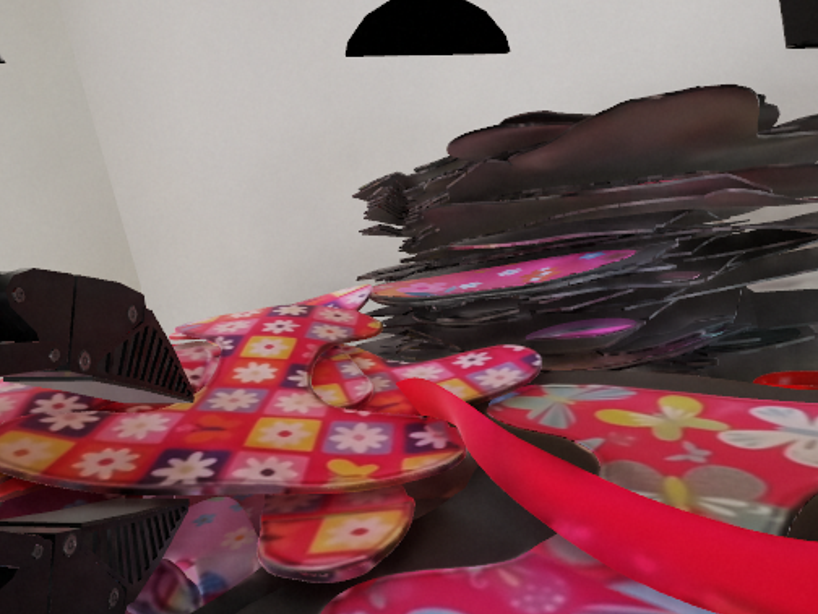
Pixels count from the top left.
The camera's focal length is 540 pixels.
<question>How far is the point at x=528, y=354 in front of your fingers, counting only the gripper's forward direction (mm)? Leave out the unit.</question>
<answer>88</answer>
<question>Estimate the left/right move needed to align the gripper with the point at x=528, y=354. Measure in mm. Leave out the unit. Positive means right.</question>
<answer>156</answer>
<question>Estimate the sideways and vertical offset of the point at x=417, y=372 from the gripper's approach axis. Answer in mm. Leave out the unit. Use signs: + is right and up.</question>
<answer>[99, 40]</answer>
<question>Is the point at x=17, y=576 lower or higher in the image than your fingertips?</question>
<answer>Lower</answer>
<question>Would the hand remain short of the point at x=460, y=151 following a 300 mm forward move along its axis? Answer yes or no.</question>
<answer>No</answer>
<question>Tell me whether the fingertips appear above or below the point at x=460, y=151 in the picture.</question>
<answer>Below</answer>
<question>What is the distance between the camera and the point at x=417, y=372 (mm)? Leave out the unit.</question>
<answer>286</answer>
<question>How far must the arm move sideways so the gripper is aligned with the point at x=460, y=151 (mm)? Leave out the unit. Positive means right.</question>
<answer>132</answer>
